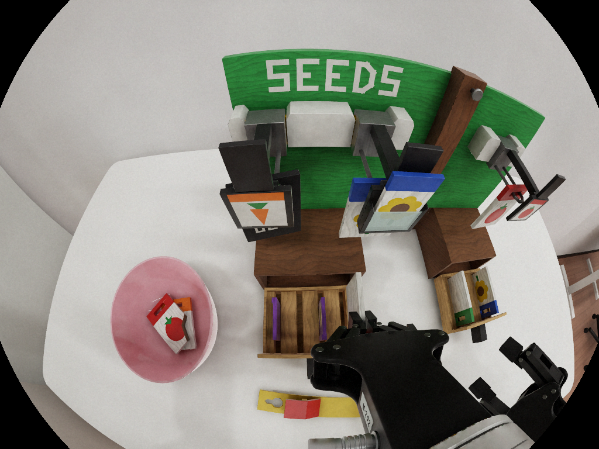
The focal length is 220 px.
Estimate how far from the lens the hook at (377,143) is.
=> about 13.3 cm
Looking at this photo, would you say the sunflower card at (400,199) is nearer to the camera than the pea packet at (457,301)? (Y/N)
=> Y
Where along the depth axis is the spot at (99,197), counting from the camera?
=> about 38.7 cm
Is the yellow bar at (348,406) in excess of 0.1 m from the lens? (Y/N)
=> Y
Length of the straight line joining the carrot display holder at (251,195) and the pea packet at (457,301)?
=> about 28.9 cm
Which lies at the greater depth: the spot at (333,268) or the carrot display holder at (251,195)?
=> the spot at (333,268)
